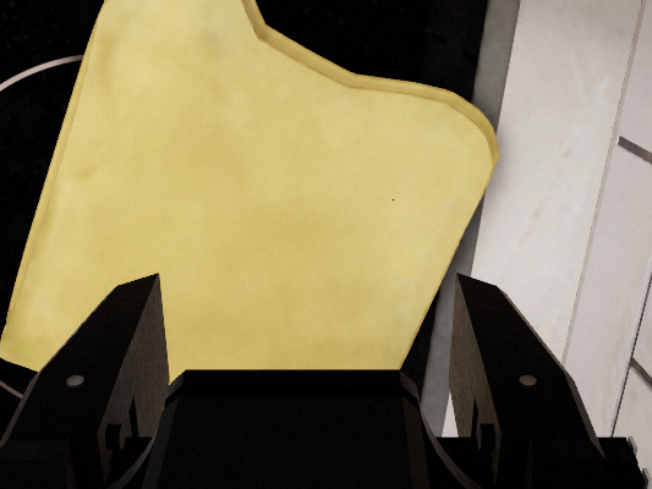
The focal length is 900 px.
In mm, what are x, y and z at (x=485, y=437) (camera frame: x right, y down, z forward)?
(23, 28, 130)

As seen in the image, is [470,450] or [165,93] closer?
[470,450]

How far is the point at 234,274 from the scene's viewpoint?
9.74 inches

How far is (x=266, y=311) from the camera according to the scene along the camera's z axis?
25.1 centimetres

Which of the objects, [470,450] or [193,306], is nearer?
[470,450]

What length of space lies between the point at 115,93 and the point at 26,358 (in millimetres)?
79

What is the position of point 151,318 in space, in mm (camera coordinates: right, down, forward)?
(-32, 13, 164)

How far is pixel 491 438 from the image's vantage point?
130 mm

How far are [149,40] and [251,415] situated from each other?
0.149 m

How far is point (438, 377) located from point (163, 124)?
0.112 metres

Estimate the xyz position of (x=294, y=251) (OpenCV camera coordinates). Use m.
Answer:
(-0.009, 0.002, 0.247)

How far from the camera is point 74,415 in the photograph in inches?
5.11

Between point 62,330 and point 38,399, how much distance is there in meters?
0.118

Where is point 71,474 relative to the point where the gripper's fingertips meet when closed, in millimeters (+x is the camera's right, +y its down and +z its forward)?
(-32, 16, -49)

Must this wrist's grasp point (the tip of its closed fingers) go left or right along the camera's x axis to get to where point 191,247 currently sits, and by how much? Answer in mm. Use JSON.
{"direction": "left", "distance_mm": 33}

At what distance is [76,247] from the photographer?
241mm

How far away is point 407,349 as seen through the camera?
10.25 inches

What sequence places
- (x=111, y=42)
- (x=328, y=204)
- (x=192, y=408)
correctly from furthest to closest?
(x=328, y=204) → (x=111, y=42) → (x=192, y=408)

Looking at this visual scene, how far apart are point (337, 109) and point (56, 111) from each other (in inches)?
2.86

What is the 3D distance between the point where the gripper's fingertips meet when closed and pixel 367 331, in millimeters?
81

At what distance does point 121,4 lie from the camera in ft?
0.721

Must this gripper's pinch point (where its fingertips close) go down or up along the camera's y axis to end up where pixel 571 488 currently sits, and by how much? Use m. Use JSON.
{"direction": "down", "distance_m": 0.018}

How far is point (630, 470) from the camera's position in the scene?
133 mm

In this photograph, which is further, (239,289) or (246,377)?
(239,289)

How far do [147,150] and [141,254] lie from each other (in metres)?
0.029

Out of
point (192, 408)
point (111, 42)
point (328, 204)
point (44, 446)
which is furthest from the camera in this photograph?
point (328, 204)

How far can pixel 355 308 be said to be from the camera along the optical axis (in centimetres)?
25.3
